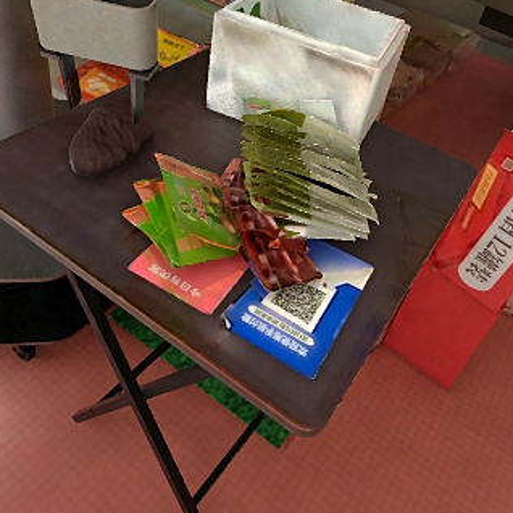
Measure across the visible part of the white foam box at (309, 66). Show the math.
Real size: about 30.2 cm
Edges: (213, 36), (386, 90)
Size in the image = sqrt((386 - 213)^2 + (90 - 36)^2) = 181 px
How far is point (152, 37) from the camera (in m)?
0.640
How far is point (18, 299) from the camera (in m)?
1.254
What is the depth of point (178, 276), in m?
0.647
